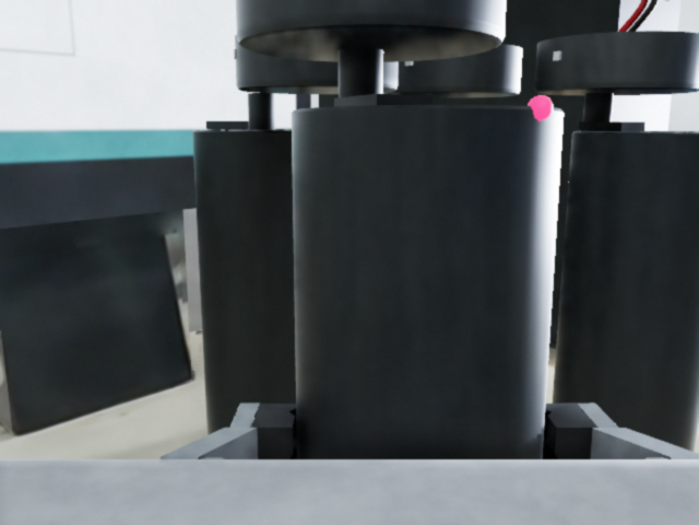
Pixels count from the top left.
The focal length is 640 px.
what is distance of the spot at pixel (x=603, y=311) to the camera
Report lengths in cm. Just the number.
26.0
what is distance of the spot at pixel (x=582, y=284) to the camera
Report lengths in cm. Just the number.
26.6
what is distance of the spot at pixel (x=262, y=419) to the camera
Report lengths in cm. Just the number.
15.2
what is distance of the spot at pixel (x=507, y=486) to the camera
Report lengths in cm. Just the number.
10.4
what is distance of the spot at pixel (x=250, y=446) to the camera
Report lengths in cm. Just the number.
14.6
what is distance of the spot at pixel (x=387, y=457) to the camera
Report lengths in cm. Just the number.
13.3
